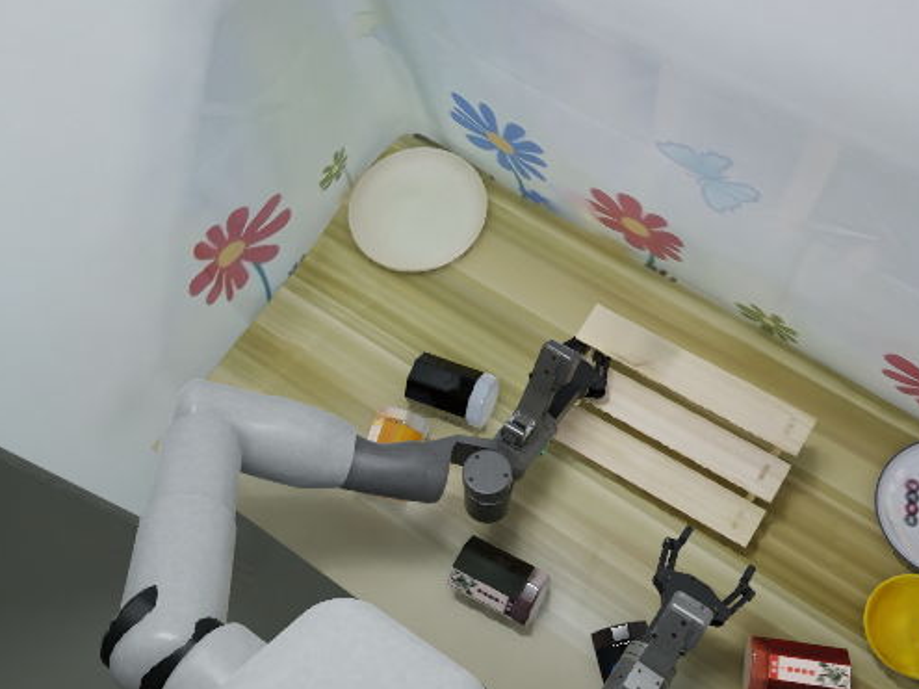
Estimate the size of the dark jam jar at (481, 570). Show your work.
True size ~ 9.2 cm
Edges: (456, 557), (521, 592)
Size in the image = sqrt((521 - 456)**2 + (592 - 557)**2) = 74 px
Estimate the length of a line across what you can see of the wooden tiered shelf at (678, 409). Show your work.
True size ~ 18.7 cm
Edges: (636, 486), (706, 360)
Size in the image = sqrt((706 - 636)**2 + (486 - 360)**2) = 144 px
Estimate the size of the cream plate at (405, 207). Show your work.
True size ~ 21.0 cm
Edges: (349, 208), (486, 208)
Size in the image = 486 - 349 = 137 px
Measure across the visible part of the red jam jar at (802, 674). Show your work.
True size ~ 9.1 cm
Edges: (768, 669), (849, 681)
Size in the image = sqrt((849 - 768)**2 + (681 - 669)**2) = 82 px
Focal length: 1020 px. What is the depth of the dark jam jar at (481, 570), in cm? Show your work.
Distance from the camera = focal length * true size / size in the image = 1020 * 9.2 / 74 = 126.8 cm
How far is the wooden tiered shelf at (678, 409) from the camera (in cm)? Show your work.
Distance from the camera = focal length * true size / size in the image = 1020 * 18.7 / 144 = 132.5 cm
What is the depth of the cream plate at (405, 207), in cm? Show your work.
Distance from the camera = focal length * true size / size in the image = 1020 * 21.0 / 137 = 156.4 cm
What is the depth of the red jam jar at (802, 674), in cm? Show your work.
Distance from the camera = focal length * true size / size in the image = 1020 * 9.1 / 82 = 113.2 cm
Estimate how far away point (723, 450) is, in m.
1.270
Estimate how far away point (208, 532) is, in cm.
91.9
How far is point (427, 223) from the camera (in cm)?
154.3
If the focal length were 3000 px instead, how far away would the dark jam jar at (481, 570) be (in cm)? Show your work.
Distance from the camera = focal length * true size / size in the image = 3000 * 9.2 / 74 = 373.0 cm
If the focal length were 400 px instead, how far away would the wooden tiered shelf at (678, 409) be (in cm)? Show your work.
Distance from the camera = focal length * true size / size in the image = 400 * 18.7 / 144 = 51.9 cm
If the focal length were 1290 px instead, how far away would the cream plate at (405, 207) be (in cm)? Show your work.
Distance from the camera = focal length * true size / size in the image = 1290 * 21.0 / 137 = 197.7 cm
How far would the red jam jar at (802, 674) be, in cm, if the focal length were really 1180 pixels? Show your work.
Distance from the camera = focal length * true size / size in the image = 1180 * 9.1 / 82 = 131.0 cm
